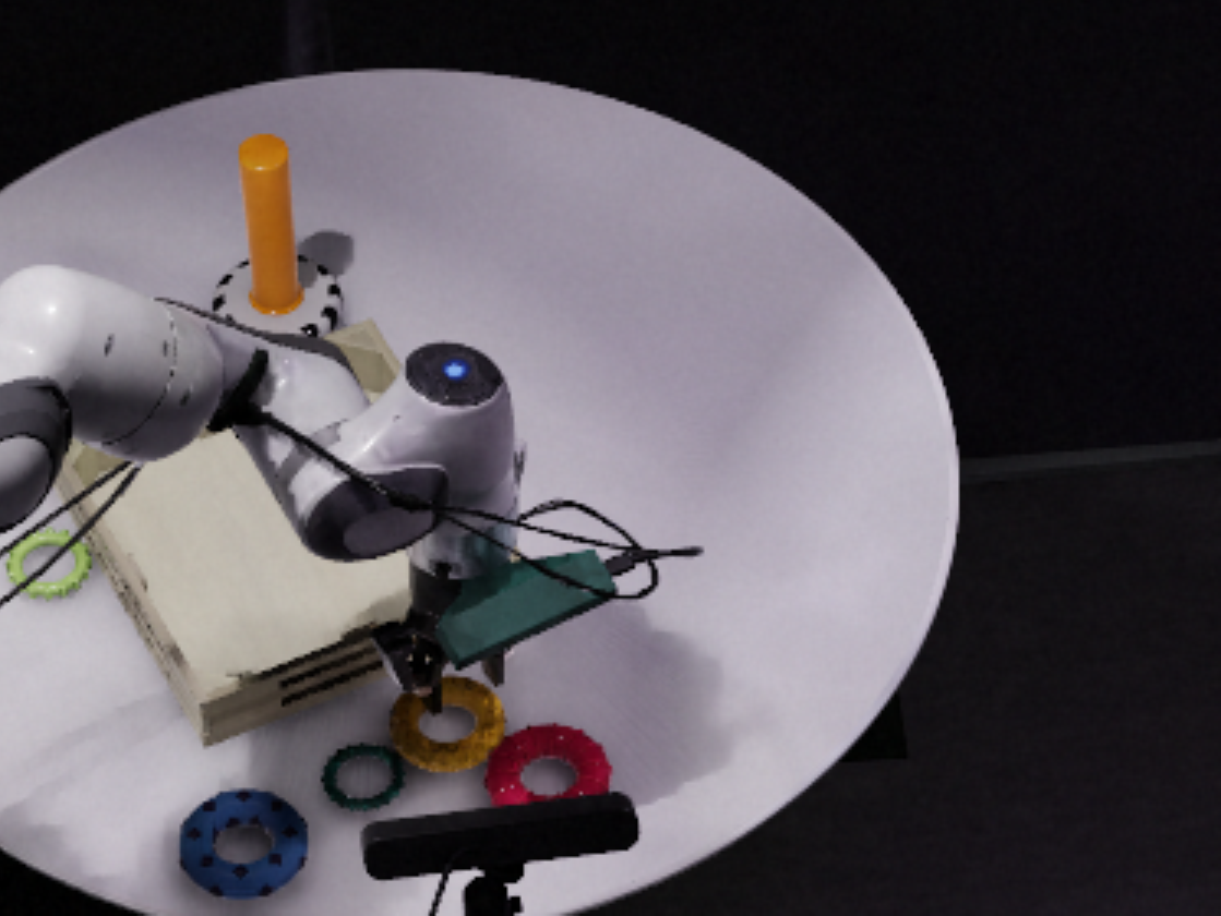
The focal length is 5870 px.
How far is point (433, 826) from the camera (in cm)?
369.9
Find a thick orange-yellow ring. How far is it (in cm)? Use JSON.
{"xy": [466, 747], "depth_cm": 440.9}
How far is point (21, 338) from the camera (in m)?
3.916
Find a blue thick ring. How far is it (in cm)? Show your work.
Location: (227, 884)
Opposite edges: (177, 844), (307, 844)
Size in pixels = 307 - 177 = 130 px
Physical size ~ 9.7 cm
Distance from the camera = focal length * physical size / size in pixels = 5870 * 9.7 / 130 = 438.0 cm
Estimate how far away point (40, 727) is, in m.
4.469
